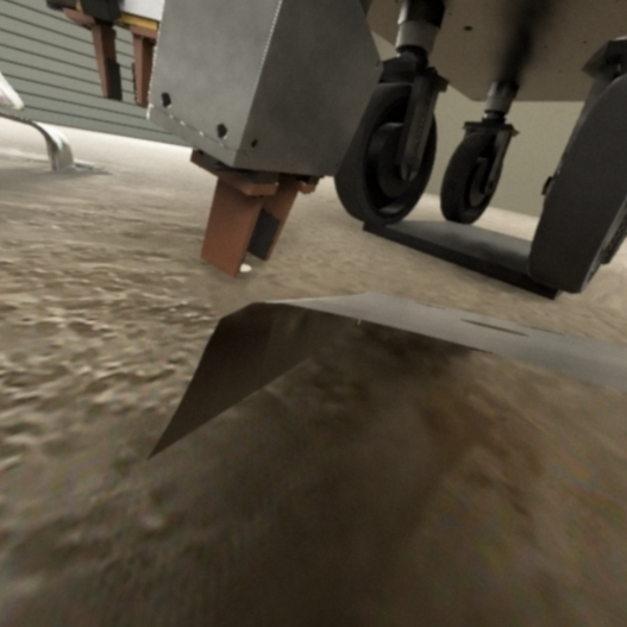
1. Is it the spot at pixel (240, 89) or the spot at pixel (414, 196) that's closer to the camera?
the spot at pixel (240, 89)
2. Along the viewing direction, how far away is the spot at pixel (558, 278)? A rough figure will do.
24 cm
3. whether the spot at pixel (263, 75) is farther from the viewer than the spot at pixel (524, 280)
no
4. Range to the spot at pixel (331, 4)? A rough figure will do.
11 cm
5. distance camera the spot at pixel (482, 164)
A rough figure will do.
54 cm
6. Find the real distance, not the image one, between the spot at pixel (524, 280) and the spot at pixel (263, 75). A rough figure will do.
32 cm
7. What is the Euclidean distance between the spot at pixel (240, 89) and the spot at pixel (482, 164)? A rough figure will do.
62 cm
